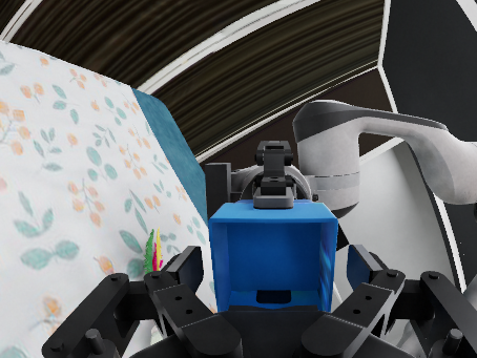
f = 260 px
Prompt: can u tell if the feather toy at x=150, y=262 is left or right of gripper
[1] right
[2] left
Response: 2

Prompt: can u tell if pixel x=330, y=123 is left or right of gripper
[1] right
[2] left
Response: 1

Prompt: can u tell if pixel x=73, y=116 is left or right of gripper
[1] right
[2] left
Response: 2

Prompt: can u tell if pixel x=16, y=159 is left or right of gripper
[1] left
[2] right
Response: 1

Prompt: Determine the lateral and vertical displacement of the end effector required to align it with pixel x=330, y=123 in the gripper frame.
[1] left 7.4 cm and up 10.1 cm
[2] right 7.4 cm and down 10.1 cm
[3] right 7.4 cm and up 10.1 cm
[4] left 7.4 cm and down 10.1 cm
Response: 3

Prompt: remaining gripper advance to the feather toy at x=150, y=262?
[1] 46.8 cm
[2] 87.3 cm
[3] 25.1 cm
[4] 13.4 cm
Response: 4

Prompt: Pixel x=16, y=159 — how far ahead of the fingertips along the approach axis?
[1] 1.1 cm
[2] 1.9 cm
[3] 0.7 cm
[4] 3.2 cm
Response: 4

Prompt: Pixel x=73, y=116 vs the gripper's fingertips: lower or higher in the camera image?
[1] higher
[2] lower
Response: 1

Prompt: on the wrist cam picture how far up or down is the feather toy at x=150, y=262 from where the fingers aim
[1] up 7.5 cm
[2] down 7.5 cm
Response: 2

